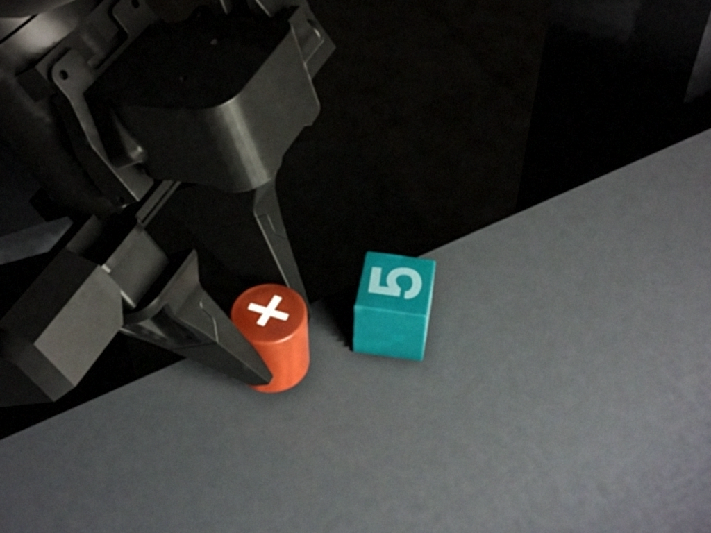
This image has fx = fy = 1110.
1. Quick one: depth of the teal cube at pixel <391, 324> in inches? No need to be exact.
Roughly 17 inches.
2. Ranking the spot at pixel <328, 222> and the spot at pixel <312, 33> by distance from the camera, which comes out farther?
I'd go with the spot at pixel <328, 222>.
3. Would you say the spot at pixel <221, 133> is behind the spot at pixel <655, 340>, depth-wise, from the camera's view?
No
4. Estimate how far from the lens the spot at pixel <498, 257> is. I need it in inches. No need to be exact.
Somewhere near 19 inches.
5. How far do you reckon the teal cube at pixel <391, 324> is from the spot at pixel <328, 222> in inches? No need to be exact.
Estimated: 30 inches.
